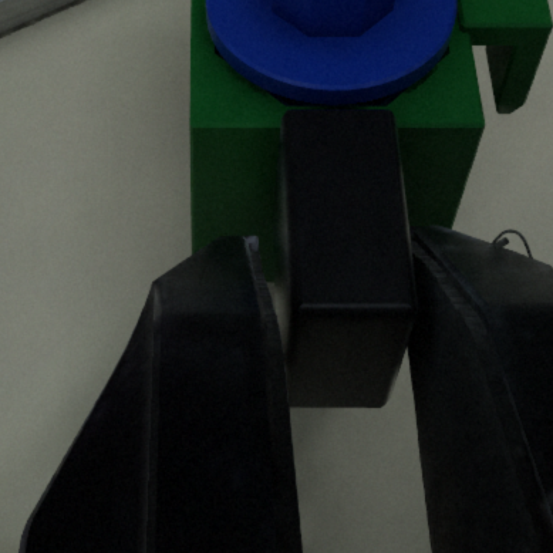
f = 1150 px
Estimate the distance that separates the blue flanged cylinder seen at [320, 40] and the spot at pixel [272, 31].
4 mm
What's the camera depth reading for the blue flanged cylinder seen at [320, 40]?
103 mm
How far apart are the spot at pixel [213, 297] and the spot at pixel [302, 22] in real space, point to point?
32 mm
